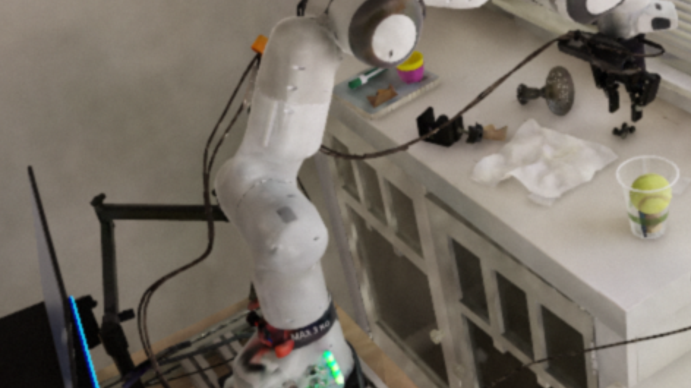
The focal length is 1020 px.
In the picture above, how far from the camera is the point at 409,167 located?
1949 mm

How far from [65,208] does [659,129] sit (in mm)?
1263

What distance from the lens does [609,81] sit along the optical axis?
177.0cm

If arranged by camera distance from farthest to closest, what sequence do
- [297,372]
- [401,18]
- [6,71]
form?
[6,71] > [297,372] > [401,18]

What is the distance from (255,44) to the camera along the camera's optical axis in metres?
1.504

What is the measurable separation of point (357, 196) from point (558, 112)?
0.632 meters

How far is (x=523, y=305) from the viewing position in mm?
1840

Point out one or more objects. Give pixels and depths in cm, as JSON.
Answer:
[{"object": "dark metal candlestick", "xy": [551, 94], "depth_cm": 193.2}, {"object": "white crumpled paper", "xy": [565, 158], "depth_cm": 180.1}]

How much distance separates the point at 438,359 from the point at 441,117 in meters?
0.718

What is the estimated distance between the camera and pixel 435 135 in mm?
1904

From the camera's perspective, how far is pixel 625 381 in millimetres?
1623

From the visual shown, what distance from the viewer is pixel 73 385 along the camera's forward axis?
1.340m

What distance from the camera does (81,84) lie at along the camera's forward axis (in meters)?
2.153

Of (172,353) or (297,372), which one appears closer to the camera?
(297,372)

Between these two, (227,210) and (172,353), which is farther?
(172,353)

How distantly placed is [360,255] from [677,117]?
96.6 cm

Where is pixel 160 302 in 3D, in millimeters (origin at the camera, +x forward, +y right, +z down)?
(2483, -444, 261)

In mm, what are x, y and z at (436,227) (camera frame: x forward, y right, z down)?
(1983, 179, 66)
